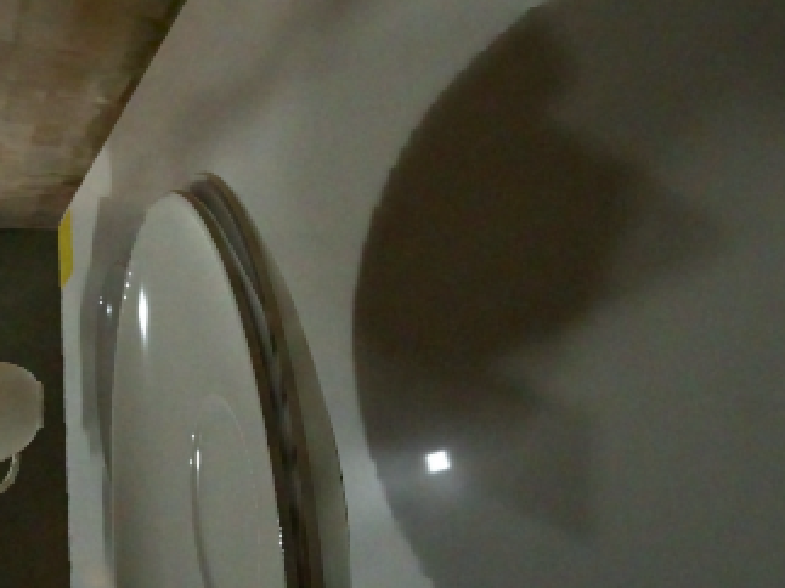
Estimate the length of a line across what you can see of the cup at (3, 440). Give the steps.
Physical size ≈ 12.3 cm
Edge pixels: (3, 362), (3, 490)
Size in the image = 490 - 362 = 128 px
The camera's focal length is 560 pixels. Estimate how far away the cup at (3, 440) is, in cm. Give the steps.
Depth = focal length × physical size / size in the image = 560 × 12.3 / 128 = 53.8 cm
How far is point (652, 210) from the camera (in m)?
0.106
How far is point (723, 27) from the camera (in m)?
0.096
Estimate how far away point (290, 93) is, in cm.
22.1
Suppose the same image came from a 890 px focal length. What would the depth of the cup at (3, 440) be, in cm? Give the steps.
Depth = focal length × physical size / size in the image = 890 × 12.3 / 128 = 85.5 cm
